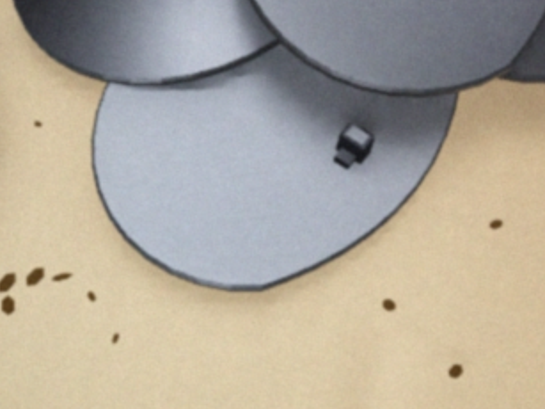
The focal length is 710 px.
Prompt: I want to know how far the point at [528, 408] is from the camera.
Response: I'd say 10.3 cm.

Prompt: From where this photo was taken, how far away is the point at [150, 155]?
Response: That's 11.6 cm.

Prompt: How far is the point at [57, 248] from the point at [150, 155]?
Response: Estimated: 2.1 cm.

